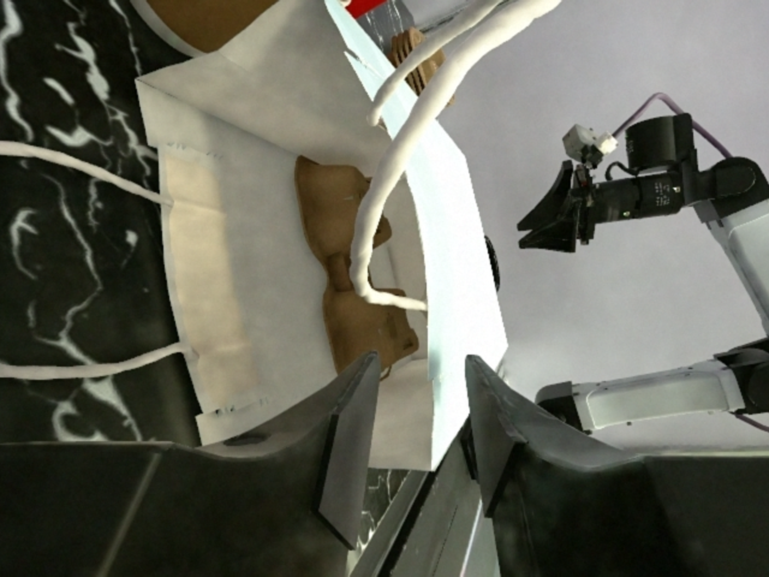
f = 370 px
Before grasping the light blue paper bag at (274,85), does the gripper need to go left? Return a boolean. True
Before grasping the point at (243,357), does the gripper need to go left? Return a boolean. True
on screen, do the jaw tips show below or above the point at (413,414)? Above.
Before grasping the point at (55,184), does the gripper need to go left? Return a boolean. True
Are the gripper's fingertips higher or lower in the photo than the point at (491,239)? Lower.
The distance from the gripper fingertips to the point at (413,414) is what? 9.3 cm.
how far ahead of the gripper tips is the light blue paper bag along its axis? 13.7 cm.
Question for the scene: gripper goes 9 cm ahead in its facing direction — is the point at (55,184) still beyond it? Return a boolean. False
